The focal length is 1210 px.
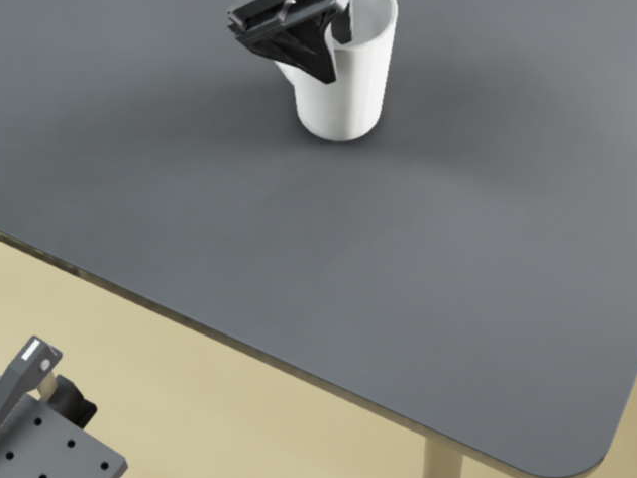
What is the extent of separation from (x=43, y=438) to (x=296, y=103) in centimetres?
34.6

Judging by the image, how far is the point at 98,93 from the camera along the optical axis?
1.022 metres

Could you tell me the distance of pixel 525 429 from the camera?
2.830ft

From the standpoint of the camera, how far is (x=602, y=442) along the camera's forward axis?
2.815 feet

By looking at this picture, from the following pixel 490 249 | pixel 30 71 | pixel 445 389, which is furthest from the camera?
pixel 30 71

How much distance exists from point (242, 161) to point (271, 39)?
175 mm

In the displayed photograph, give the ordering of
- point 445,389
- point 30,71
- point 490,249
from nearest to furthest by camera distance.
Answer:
1. point 445,389
2. point 490,249
3. point 30,71

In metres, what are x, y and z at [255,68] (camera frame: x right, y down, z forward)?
(-0.054, -0.147, 1.037)

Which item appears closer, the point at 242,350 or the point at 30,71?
the point at 242,350

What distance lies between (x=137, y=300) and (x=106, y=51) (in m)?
0.245

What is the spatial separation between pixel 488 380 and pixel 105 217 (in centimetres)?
32.4

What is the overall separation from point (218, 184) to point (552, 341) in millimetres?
291

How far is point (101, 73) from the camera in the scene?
1.033m

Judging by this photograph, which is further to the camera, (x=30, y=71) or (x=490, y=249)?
(x=30, y=71)

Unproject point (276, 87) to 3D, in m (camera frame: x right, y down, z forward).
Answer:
(-0.036, -0.129, 1.026)

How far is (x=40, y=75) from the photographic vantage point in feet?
3.386

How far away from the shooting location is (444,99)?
101.9cm

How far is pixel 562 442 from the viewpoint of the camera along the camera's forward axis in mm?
858

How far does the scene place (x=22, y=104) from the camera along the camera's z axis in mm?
1015

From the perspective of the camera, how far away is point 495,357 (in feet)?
2.929

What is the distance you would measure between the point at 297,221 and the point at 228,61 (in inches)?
6.91

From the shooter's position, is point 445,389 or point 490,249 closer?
point 445,389

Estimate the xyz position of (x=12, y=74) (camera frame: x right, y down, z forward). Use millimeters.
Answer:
(-261, -141, 1032)
